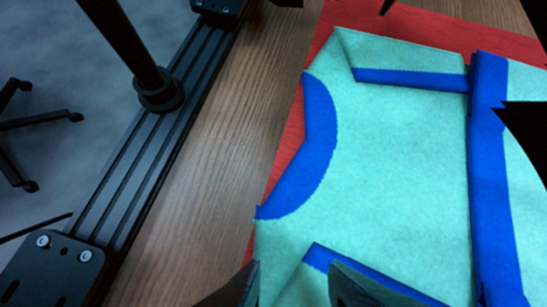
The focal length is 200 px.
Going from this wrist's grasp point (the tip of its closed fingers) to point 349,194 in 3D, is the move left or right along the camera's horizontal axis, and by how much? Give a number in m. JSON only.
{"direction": "right", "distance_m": 0.046}

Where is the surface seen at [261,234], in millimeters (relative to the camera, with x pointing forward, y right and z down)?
(135, -8, 54)

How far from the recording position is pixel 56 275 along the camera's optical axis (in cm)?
16.1

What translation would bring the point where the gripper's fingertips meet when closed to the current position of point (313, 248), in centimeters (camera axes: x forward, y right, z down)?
(3.9, 1.6, 0.8)

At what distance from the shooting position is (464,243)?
14.1 cm

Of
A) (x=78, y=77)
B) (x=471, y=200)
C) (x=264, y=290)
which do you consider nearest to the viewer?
(x=264, y=290)

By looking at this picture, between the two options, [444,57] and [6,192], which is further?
[6,192]

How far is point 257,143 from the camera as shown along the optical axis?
0.259 meters

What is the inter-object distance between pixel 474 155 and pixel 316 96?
0.439 ft

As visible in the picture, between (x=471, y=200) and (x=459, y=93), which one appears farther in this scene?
(x=459, y=93)

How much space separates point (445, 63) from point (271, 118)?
190mm

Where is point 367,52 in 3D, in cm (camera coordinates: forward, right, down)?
(19.3, 9.0, -9.7)

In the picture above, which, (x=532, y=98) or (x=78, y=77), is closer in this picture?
(x=532, y=98)

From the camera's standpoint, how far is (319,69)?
188 mm

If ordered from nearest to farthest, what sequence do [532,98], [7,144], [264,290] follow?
[264,290] → [532,98] → [7,144]

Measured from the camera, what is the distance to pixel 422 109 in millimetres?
179

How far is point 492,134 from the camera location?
0.168 metres

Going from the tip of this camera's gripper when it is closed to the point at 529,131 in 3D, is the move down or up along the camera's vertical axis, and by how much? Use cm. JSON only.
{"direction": "up", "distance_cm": 5.4}

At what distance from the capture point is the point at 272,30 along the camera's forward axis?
1.086ft

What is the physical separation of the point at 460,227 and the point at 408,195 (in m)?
0.040

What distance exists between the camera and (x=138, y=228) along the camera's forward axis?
0.210 metres

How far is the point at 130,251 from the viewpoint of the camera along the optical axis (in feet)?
0.681

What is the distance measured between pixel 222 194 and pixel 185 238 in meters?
0.059

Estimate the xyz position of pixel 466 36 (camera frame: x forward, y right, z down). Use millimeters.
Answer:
(223, 213, -130)

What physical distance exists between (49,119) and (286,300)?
1.380 m

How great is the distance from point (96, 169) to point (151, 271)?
3.450ft

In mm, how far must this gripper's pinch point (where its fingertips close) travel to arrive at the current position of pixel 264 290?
48
